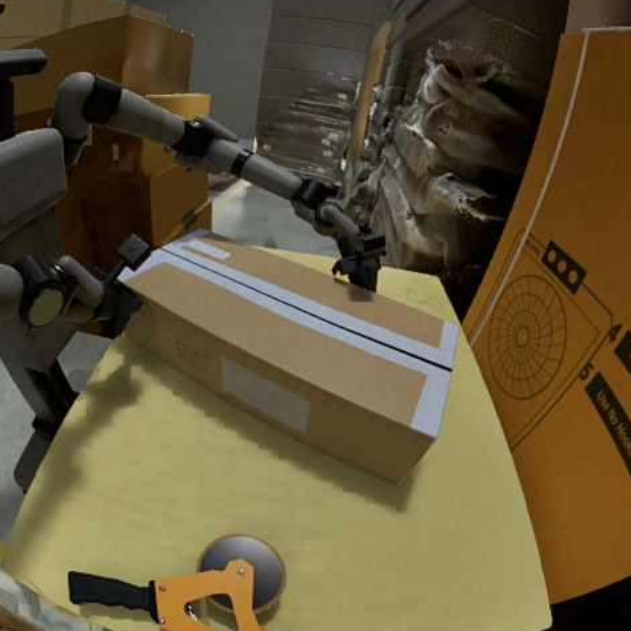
[request] How far are the brown cardboard box at column 352, row 379 and the point at column 264, row 319 from each other?
a) 31.1 cm
b) 16.3 cm
[reply] b) 16.3 cm
[request] How far are the orange tape dispenser gun at column 242, row 579 and the point at column 310, row 292 from each other?
a) 19.4 cm
b) 29.5 cm
c) 67.7 cm
d) 44.6 cm
[reply] d) 44.6 cm
[request] How far are the point at column 262, row 364 and the point at column 47, row 360 from each other?
a) 43.0 cm
b) 11.6 cm
c) 6.0 cm
d) 22.3 cm
[reply] a) 43.0 cm
[request] How far are the point at column 523, row 268 and the point at column 248, row 295 from each other?
a) 53.7 cm
b) 113.1 cm
[reply] a) 53.7 cm
[request] Looking at this photo, what's the depth of the brown cardboard box at column 352, row 379?
a) 42.5 cm
b) 28.2 cm
c) 64.2 cm
[reply] a) 42.5 cm
[request] Determine the additional camera distance of the point at column 47, row 360 over the orange tape dispenser gun at column 242, row 579.
a) 35.7 cm
b) 20.0 cm
c) 113.9 cm
d) 63.8 cm
[reply] b) 20.0 cm
